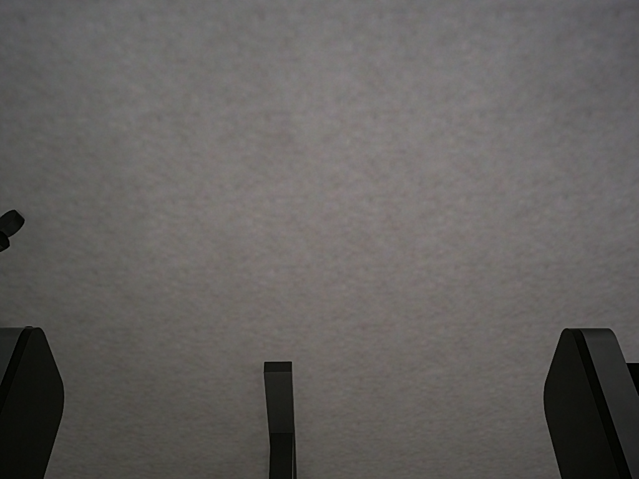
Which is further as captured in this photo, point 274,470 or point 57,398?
point 274,470

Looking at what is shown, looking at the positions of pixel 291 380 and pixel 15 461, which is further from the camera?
pixel 291 380

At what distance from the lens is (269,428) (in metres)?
2.028

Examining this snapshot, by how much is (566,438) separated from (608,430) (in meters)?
0.017

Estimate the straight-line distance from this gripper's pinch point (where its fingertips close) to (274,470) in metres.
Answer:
1.920

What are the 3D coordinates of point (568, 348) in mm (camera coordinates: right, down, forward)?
(40, 18, 121)

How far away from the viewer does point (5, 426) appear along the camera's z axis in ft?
0.359

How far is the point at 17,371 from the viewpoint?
4.47 inches

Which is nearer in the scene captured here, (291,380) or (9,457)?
(9,457)

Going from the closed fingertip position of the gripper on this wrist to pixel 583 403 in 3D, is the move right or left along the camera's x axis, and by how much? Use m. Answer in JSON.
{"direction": "right", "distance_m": 0.043}

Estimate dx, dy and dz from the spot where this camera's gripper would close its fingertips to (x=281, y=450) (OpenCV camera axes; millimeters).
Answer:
(-97, 544, 1869)

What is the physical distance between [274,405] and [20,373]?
1887mm

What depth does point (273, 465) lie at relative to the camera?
196.9 cm

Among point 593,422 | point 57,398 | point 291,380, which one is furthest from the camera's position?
point 291,380

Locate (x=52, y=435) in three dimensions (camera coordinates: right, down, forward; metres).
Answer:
(-0.045, 0.033, 0.129)

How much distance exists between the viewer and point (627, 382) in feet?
0.366

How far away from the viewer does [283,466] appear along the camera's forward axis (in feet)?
6.452

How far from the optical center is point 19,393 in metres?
0.114

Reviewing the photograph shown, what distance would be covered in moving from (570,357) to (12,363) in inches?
3.41

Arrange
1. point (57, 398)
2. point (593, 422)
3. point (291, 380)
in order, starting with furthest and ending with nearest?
1. point (291, 380)
2. point (57, 398)
3. point (593, 422)

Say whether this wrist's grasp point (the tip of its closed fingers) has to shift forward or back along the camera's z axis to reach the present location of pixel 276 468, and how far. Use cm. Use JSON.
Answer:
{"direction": "forward", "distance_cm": 183.1}

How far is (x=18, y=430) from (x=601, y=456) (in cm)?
8.6

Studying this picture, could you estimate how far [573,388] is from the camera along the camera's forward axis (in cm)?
11.9

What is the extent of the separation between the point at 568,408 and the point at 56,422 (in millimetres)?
86

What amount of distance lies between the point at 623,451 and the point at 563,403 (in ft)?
0.067

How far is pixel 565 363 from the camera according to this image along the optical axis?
122mm

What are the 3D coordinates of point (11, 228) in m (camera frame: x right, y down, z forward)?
(-0.616, -0.022, 1.509)
